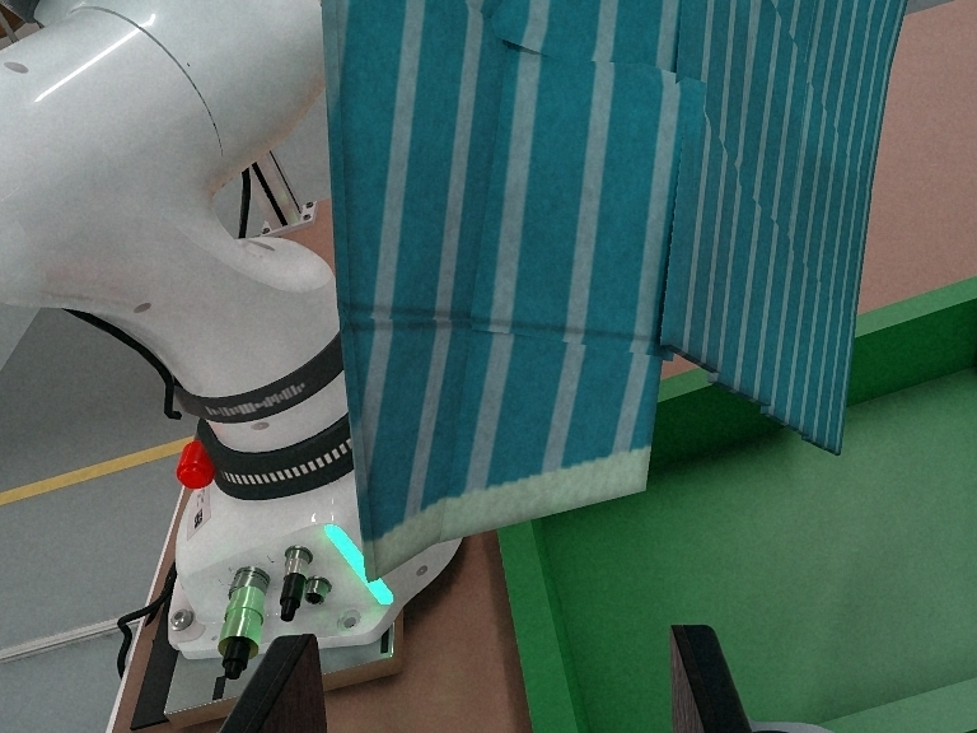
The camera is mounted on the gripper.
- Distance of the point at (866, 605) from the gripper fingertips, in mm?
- 422 millimeters
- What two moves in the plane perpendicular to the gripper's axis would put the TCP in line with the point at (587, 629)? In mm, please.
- 35 millimeters right, then 164 millimeters down
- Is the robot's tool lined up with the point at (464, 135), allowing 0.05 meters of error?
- no
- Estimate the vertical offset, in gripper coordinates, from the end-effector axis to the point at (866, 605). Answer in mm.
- 131 millimeters down
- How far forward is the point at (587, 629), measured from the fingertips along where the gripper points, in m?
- 0.385 meters
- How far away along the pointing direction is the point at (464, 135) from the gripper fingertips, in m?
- 0.093 meters
